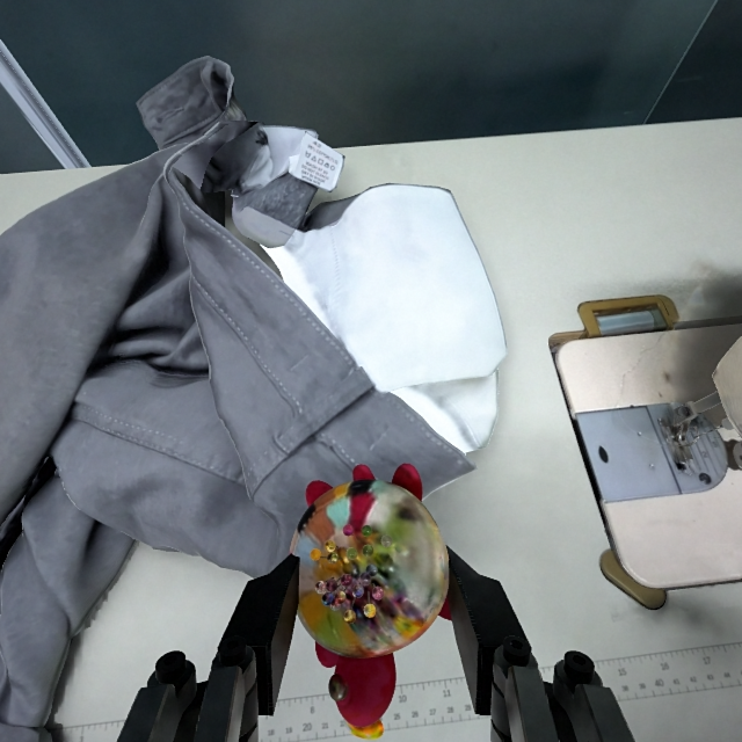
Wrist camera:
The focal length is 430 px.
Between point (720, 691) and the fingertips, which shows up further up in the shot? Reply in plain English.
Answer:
In the shot, the fingertips appear further up.
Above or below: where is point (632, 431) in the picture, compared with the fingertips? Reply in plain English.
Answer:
In the picture, point (632, 431) is above the fingertips.
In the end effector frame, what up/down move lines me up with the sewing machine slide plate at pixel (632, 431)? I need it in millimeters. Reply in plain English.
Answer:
Nudge it 8 mm up.
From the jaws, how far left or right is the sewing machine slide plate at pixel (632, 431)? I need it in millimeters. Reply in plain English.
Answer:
Should be 185 mm right.
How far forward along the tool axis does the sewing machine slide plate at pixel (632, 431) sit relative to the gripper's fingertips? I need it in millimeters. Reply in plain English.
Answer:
About 138 mm, forward only.
